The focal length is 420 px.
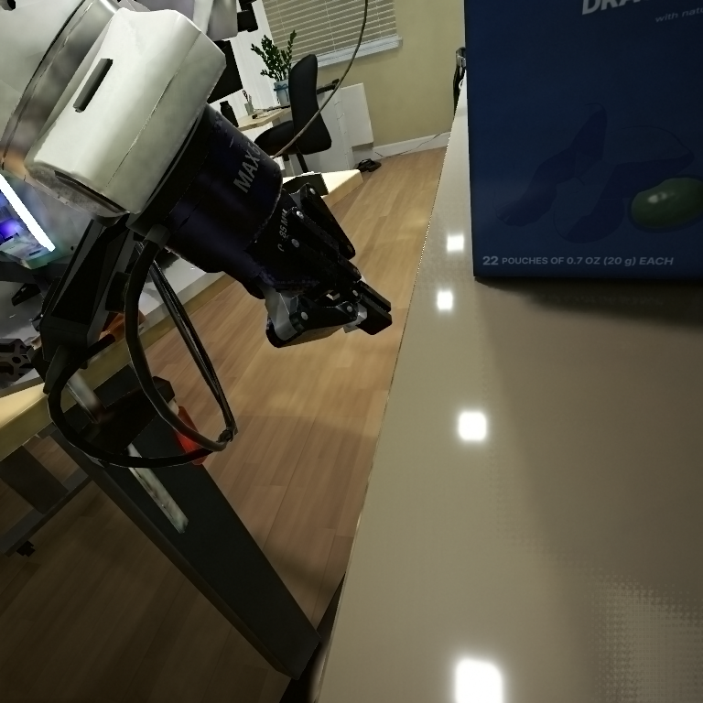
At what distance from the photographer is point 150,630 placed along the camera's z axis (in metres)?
1.031

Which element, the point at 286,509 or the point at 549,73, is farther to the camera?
the point at 286,509

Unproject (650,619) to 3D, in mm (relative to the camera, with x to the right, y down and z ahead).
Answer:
(62, 55, 86)

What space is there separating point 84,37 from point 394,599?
8.34 inches

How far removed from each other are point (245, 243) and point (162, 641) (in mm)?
1160

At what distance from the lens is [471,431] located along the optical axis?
13.5 centimetres

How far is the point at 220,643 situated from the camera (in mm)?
970

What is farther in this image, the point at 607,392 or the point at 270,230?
the point at 270,230

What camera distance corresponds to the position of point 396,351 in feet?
5.571

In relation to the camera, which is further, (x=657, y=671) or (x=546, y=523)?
(x=546, y=523)

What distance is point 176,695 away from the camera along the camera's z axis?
35.68 inches

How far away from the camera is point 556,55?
0.148 meters

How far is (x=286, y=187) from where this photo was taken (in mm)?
528

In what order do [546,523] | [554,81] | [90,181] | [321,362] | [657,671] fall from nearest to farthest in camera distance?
[657,671]
[546,523]
[90,181]
[554,81]
[321,362]

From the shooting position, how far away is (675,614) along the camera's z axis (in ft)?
0.282

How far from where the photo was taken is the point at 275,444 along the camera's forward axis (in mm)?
1437

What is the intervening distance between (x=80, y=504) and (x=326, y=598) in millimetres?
969

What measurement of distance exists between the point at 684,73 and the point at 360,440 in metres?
1.286

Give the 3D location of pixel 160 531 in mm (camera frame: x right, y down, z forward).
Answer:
(-220, 207, 481)

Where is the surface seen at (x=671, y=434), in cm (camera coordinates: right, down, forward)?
(9.1, 2.3, 11.8)

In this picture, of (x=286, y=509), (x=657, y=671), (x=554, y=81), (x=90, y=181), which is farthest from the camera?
(x=286, y=509)

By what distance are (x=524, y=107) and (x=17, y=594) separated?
5.448ft

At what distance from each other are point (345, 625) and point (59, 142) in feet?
0.584
